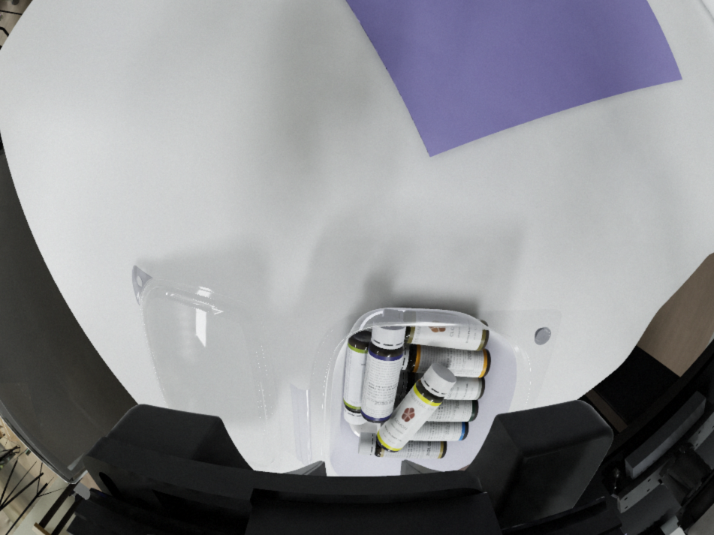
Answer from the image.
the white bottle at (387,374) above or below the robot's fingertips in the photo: above
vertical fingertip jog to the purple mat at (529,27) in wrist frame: up 269 millimetres
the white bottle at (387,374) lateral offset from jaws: right 16 millimetres
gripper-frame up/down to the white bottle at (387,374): up 11 millimetres
